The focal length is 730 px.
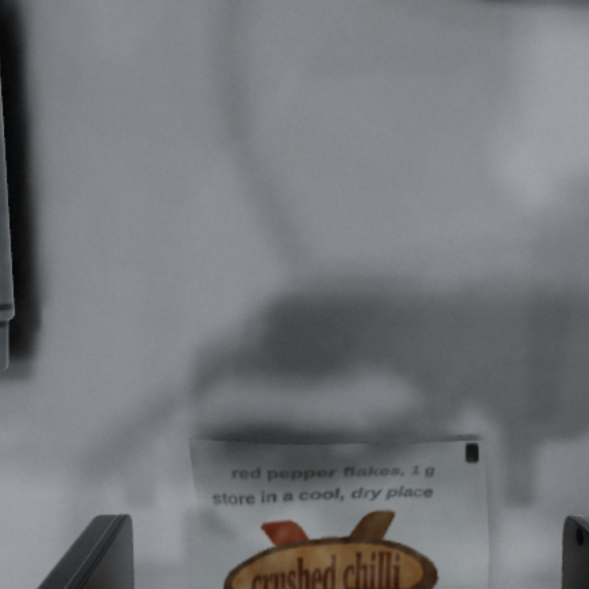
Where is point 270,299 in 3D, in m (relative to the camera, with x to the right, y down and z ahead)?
(-0.005, 0.001, 0.148)

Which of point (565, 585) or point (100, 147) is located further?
point (100, 147)

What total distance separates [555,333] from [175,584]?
0.308 ft

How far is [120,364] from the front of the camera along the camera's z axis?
0.148m

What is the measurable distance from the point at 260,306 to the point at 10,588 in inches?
3.08

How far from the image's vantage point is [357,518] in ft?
0.481

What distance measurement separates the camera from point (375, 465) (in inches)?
5.76

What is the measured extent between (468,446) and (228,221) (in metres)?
0.067

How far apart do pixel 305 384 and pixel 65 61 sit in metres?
0.082

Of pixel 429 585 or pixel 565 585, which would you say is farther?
pixel 429 585

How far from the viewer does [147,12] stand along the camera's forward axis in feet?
0.479

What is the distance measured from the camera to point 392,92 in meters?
0.147

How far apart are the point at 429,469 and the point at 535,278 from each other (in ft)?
0.146

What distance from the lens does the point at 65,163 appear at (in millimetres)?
147

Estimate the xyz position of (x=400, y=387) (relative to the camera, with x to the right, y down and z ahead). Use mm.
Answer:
(22, 19, 149)

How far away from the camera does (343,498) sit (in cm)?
14.6

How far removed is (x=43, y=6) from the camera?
14.6cm

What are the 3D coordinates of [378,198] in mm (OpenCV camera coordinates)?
(17, -19, 148)

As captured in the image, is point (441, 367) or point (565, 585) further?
point (441, 367)

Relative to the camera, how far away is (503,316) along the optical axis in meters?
0.149
